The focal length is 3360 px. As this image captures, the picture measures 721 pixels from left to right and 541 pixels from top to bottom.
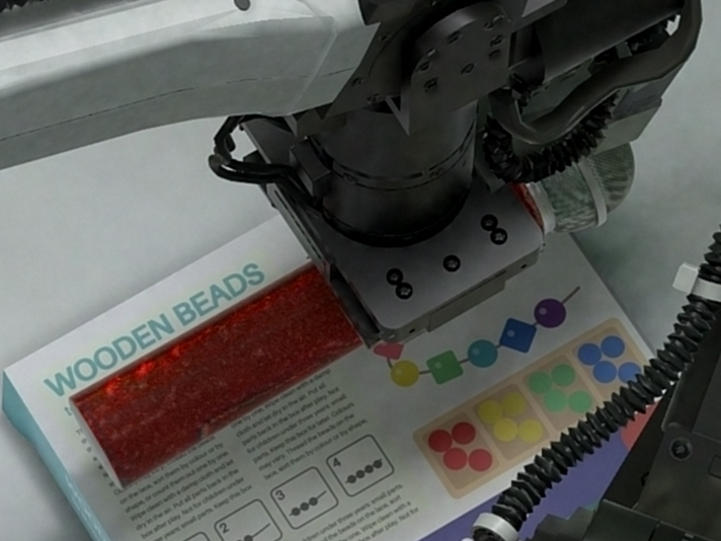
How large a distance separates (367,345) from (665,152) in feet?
0.788

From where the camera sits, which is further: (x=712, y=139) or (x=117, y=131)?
(x=712, y=139)

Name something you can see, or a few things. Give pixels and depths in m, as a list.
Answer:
- red handheld microphone [137, 421]: 1.195 m

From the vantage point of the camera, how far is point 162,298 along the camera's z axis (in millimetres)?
1290

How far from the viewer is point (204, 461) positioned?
1.264 m

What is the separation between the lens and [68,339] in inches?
50.52

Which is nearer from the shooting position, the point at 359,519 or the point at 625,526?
the point at 625,526

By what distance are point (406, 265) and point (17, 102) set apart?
0.864ft

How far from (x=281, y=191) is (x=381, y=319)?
61mm

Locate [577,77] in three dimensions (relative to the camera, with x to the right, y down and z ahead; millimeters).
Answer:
(75, -67, 1163)

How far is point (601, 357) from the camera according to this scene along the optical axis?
1280 mm

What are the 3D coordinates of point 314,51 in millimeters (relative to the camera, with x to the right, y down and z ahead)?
(-13, -62, 958)

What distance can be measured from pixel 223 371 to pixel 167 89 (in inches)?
10.78

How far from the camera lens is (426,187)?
110.1cm

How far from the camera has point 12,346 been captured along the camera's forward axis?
4.323 ft

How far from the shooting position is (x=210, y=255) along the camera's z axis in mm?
1297

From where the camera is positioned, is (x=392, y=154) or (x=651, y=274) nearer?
(x=392, y=154)

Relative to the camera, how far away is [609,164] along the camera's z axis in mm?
1227
